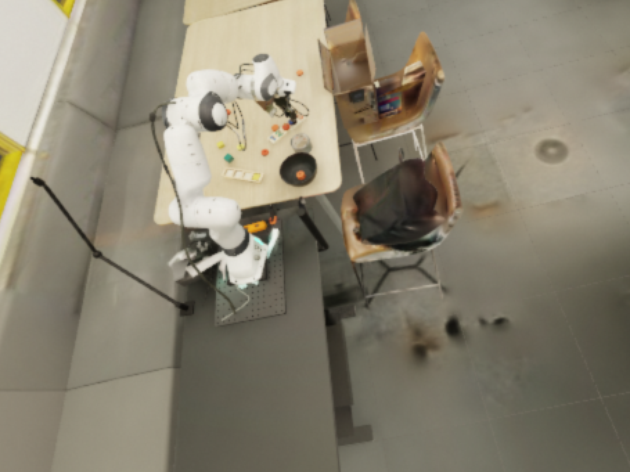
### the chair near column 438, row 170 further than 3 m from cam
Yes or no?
No

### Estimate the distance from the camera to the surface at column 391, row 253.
1.62 m

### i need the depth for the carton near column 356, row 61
2.04 m

